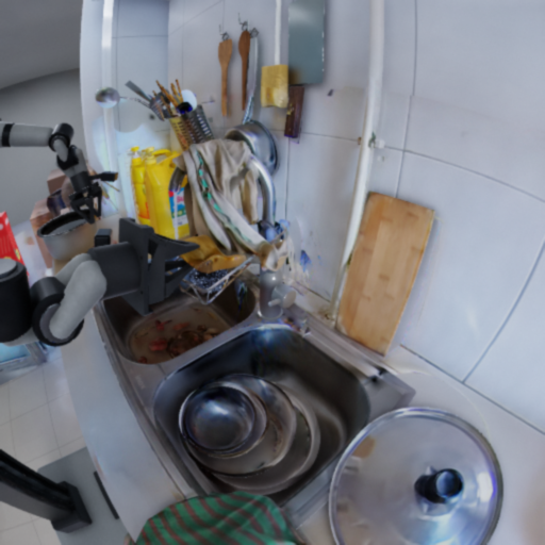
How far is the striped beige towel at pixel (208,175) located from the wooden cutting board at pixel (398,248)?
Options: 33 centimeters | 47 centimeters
33 centimeters
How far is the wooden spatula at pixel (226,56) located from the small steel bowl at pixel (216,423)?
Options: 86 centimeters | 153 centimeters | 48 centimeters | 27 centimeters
86 centimeters
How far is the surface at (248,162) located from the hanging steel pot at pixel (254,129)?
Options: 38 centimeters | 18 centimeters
18 centimeters
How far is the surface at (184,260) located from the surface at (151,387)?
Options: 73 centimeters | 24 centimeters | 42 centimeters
24 centimeters
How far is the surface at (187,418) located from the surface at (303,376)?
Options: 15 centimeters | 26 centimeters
26 centimeters
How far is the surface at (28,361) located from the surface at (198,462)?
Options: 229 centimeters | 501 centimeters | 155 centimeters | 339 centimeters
155 centimeters
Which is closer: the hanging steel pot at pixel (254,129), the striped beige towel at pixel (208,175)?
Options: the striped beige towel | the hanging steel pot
the striped beige towel
